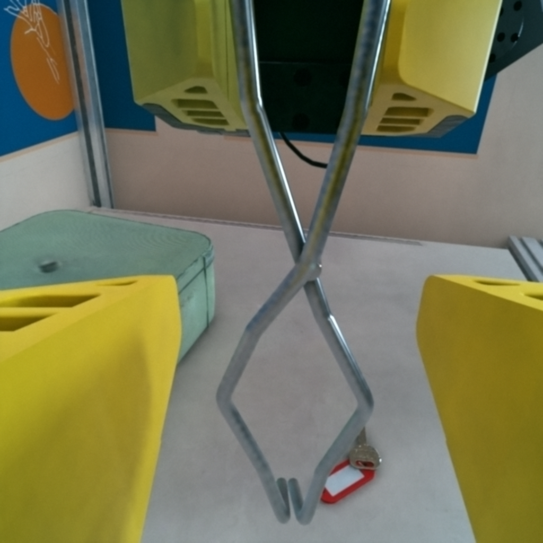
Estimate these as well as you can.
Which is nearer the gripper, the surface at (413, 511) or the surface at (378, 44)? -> surface at (378, 44)
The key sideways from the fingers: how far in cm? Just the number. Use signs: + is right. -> +5.0
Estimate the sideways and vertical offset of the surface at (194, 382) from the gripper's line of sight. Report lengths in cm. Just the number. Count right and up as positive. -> (-7.8, -24.2)
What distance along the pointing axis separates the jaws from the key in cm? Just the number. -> 14.1
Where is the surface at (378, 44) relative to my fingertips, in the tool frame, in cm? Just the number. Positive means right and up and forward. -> (+1.4, +4.5, +1.8)
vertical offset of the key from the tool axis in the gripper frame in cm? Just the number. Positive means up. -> -24.6
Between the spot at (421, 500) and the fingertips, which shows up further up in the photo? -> the fingertips
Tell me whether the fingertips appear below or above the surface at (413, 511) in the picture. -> above
